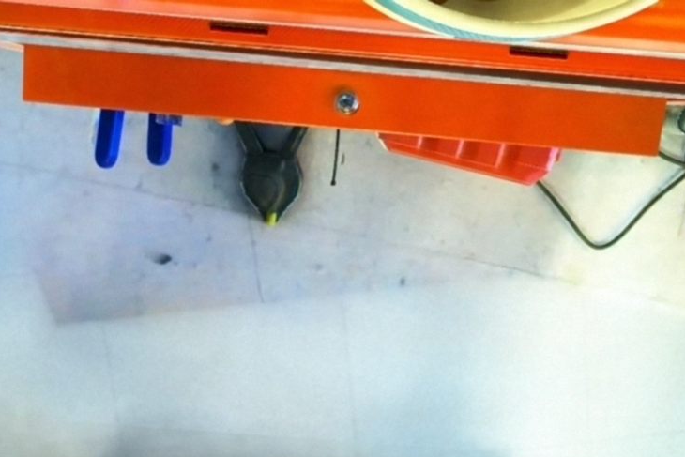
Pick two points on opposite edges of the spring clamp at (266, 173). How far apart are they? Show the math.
Physical size ≈ 7.3 cm
Edge pixels: (241, 171), (301, 176)
Apparent size = √((301 - 241)² + (176 - 171)²) = 60 px
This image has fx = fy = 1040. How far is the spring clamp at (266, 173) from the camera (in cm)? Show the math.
Distance from the camera = focal length · physical size / apparent size = 1040 · 7.3 / 60 = 126.5 cm
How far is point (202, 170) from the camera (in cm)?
128.2
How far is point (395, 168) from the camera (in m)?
1.284
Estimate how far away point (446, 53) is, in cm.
61.2
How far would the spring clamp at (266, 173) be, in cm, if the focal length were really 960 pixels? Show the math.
Distance from the camera = focal length · physical size / apparent size = 960 · 7.3 / 60 = 116.8 cm
